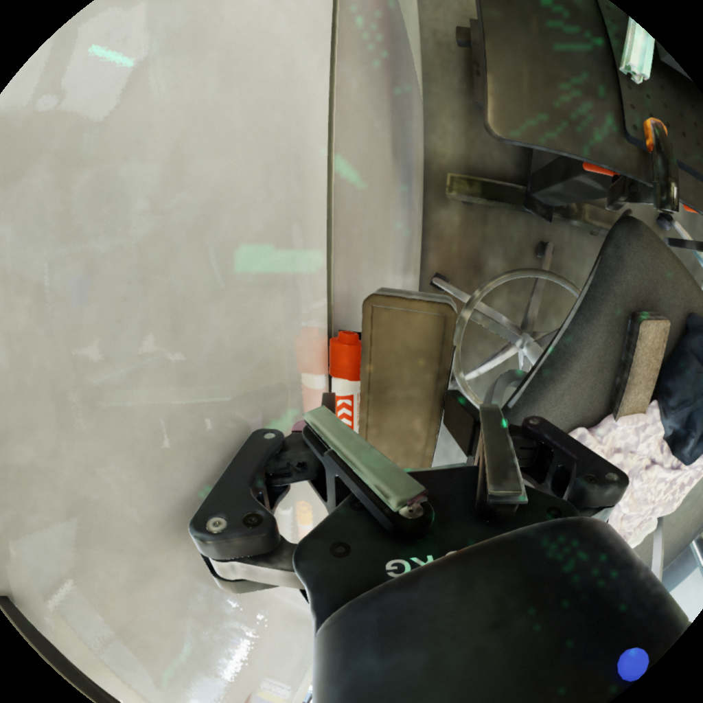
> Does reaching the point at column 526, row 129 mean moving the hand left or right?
My answer: right.
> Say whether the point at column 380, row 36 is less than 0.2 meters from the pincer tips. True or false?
False.
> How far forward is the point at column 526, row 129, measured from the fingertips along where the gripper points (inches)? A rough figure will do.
It's 3 inches.
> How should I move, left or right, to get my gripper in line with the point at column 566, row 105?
My answer: right.
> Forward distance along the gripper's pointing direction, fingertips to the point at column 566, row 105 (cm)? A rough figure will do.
Estimated 5 centimeters.
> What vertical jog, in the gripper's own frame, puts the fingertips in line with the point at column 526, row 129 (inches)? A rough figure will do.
Shift 9 inches up.
